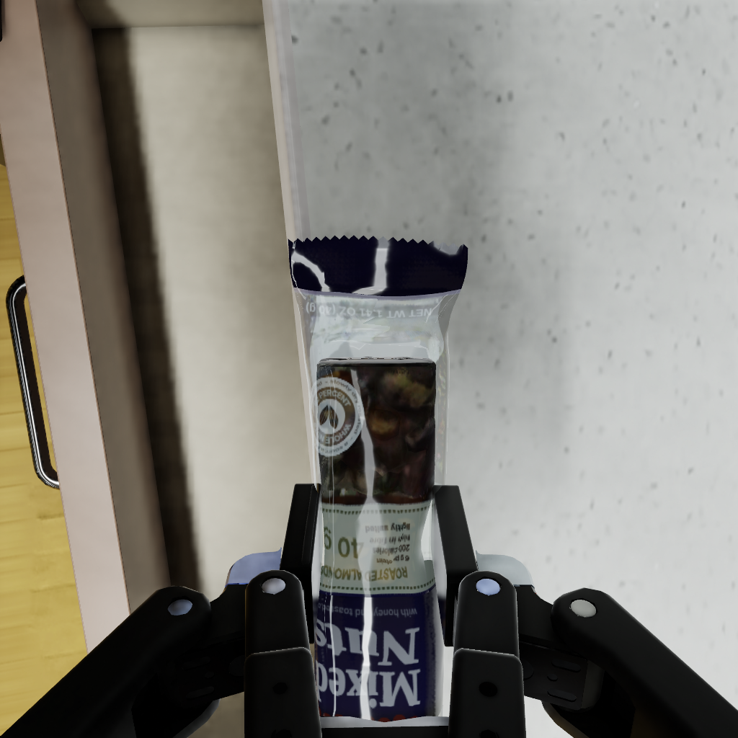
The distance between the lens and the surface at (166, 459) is 0.388 meters.
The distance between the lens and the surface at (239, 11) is 0.346 meters.
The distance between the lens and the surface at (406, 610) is 0.175 meters.
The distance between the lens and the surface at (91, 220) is 0.291 meters.
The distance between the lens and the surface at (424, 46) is 0.225 meters.
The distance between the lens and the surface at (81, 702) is 0.113 meters.
